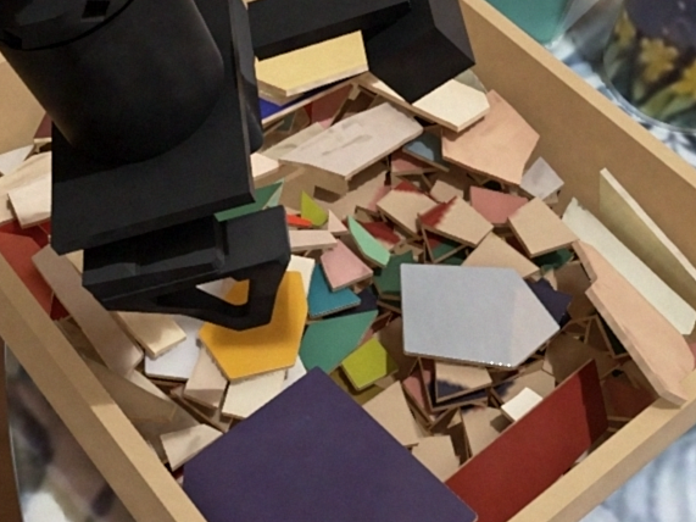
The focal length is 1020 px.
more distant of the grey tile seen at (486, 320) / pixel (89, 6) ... The grey tile seen at (486, 320).
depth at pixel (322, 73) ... 531mm.
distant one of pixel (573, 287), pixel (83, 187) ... Pixel (573, 287).
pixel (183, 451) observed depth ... 422mm.
